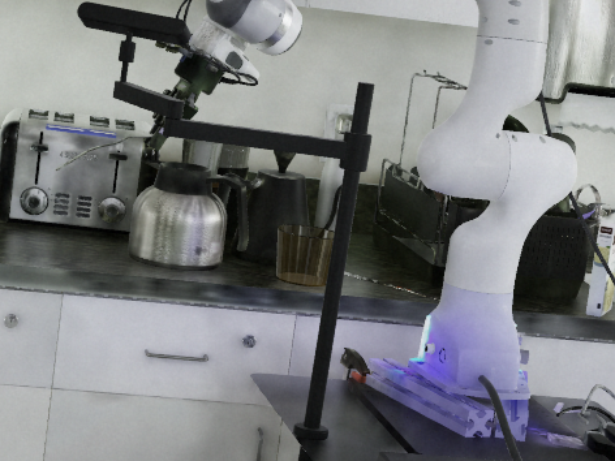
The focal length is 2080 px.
[INFO] depth to the steel coffee carafe at (158,232): 3.54m.
[INFO] nearest pick (pixel (570,185), the black dish rack at (412,245)): Pixel (570,185).
[INFO] real distance the black dish rack at (412,245) to pixel (485,281): 0.81m.
[INFO] pixel (25,169) depth estimate: 3.73m.
[INFO] foreground pick, pixel (464,47) vs pixel (461,113): Pixel (461,113).
[INFO] measured distance pixel (25,169) to the steel coffee carafe at (158,232): 0.33m.
[INFO] camera range to pixel (82,321): 3.47m.
[INFO] pixel (352,417) observed depth: 3.20m.
